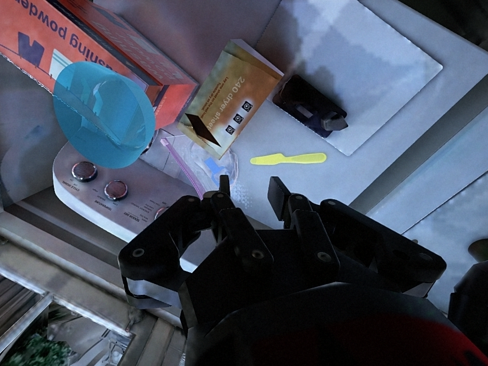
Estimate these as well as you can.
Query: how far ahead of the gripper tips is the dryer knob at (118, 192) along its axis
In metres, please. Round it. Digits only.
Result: 0.27
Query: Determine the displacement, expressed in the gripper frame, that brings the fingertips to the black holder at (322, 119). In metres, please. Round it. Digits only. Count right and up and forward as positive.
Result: (0.18, 0.03, 0.25)
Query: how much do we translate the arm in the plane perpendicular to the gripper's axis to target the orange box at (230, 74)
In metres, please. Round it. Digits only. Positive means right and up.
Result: (0.00, 0.10)
